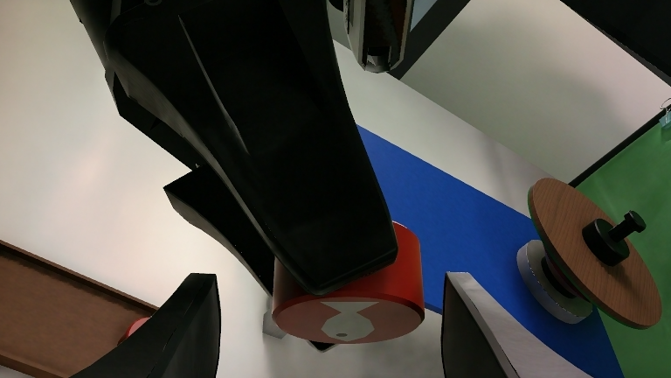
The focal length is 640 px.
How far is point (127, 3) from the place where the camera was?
158 millimetres

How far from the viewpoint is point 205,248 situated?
1.777 feet

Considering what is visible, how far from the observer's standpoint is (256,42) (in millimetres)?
159

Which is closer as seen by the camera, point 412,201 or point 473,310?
point 473,310

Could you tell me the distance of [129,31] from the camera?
0.140 metres

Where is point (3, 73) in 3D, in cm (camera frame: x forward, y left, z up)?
(53.2, 27.6, 9.6)

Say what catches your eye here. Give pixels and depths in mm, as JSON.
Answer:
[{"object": "black knobbed cylinder", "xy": [605, 234], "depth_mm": 553}, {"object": "disc", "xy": [626, 304], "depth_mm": 529}]

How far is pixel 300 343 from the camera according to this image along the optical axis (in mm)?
537

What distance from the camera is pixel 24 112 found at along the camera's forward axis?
51.9cm

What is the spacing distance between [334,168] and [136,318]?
14.03 inches

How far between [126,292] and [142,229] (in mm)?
63

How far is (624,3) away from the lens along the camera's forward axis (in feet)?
2.857

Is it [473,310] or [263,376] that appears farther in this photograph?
[263,376]

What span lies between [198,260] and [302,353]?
0.116 m

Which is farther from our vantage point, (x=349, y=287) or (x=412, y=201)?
(x=412, y=201)

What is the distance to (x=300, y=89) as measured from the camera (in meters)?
0.150

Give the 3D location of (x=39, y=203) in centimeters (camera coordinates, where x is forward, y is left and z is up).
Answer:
(47.4, 21.9, -1.1)
